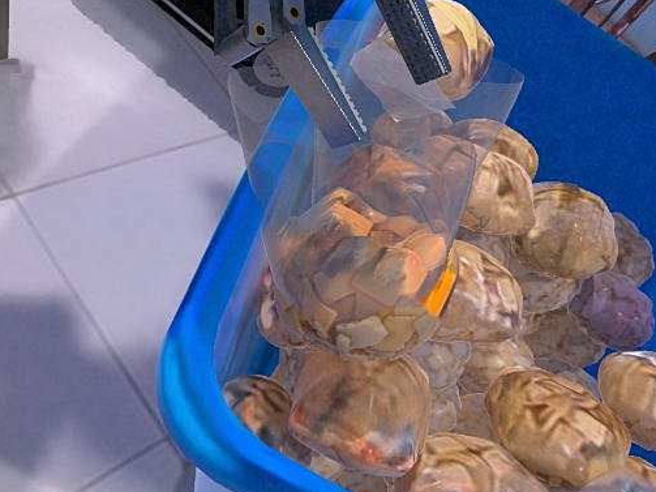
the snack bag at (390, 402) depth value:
18 in
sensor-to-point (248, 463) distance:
12 in
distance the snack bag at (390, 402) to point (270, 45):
11 in
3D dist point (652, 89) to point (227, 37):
27 in
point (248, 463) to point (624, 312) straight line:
22 in
